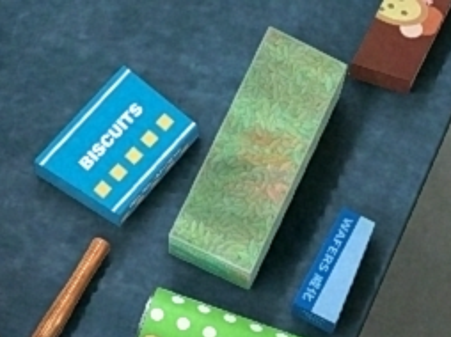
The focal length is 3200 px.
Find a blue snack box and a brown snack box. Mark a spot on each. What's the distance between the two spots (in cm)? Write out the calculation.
Blue snack box: pixel (123, 132), depth ~ 336.2 cm
Brown snack box: pixel (386, 41), depth ~ 341.9 cm
Difference in the image plane ~ 29.2 cm
Depth difference = 341.9 - 336.2 = 5.7 cm
Straight-line distance = sqrt(difference in the image plane**2 + depth difference**2) = sqrt(29.2**2 + 5.7**2) = 29.8 cm
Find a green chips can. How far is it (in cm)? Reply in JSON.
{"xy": [176, 320], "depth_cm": 331.3}
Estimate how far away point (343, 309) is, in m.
3.408
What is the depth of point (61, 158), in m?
3.348
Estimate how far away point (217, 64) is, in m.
3.444
